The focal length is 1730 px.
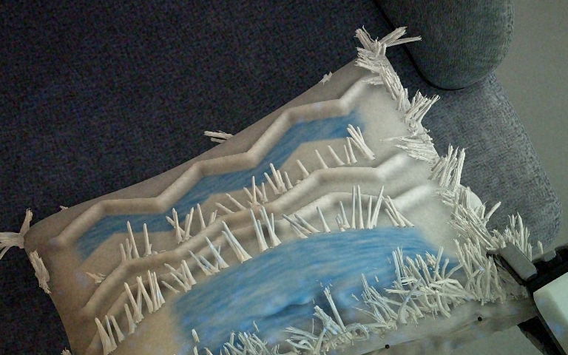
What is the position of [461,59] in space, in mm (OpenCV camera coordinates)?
(177, -117, 1721)

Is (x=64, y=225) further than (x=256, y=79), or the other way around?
(x=256, y=79)

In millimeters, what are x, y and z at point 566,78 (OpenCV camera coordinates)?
(366, -128, 2240)

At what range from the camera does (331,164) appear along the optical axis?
159.4 cm

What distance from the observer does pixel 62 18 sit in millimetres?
1815

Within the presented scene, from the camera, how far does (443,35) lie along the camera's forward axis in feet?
5.642

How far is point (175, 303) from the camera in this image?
1.469m

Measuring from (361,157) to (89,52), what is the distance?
1.200 ft

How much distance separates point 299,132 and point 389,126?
3.44 inches

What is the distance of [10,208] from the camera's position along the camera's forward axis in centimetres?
179.0

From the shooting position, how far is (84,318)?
5.157ft

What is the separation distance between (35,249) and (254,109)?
0.275 m

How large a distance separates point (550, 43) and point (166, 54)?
64.4cm

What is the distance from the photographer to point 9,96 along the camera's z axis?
1.805 metres

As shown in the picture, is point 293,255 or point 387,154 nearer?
point 293,255

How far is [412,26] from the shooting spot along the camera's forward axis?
5.799ft
